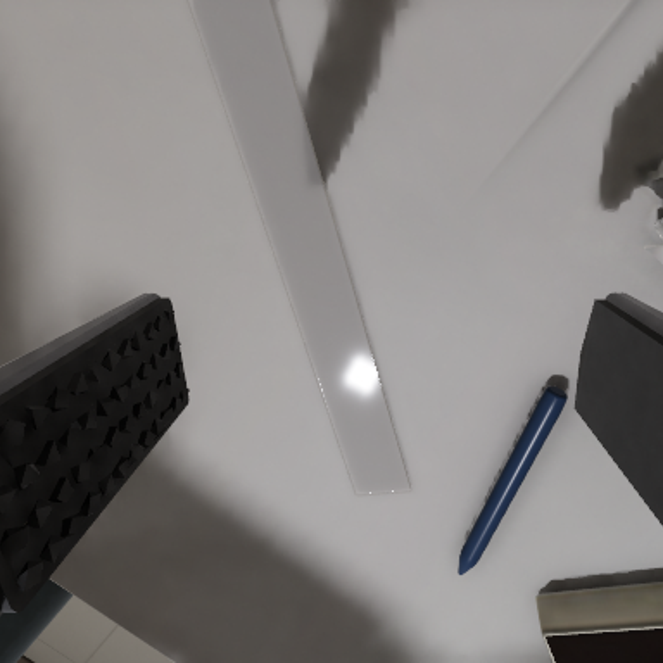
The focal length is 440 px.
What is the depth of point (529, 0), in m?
0.116
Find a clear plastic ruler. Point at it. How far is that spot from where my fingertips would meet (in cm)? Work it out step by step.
Where the fingertips would meet: at (376, 353), depth ≈ 9.1 cm
Clear plastic ruler: at (247, 73), depth ≈ 13.4 cm
Ahead = object depth − fingertip depth = 13.4 − 9.1 = 4.3 cm
Right of the fingertips ≈ -3.8 cm
Down from the fingertips ≈ -8.4 cm
Distance = √(ahead² + right² + down²) = √(4.3² + (-3.8)² + (-8.4)²) = 10.2 cm
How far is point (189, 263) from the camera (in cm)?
16.6
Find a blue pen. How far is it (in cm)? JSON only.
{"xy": [529, 449], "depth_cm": 15.8}
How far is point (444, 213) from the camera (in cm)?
14.1
